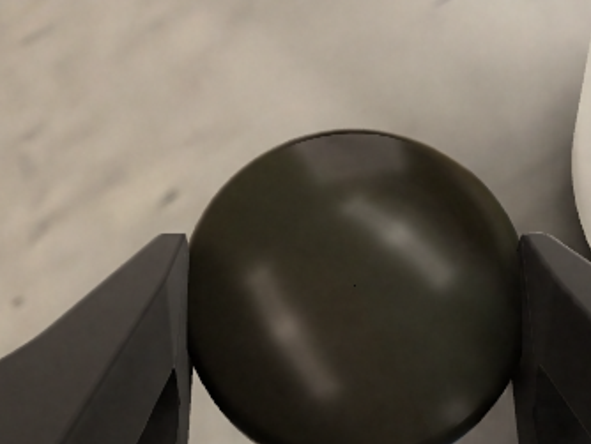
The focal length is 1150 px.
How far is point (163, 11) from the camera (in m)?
0.206
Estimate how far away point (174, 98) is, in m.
0.202
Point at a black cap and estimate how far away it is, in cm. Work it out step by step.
Pixel: (308, 287)
Opposite edges: (188, 301), (521, 301)
Apparent size = 521 - 188 = 333 px
Actual size ~ 3.3 cm
Depth = focal length * actual size / apparent size = 1150 * 3.3 / 333 = 11.4 cm
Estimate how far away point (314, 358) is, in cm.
11.3
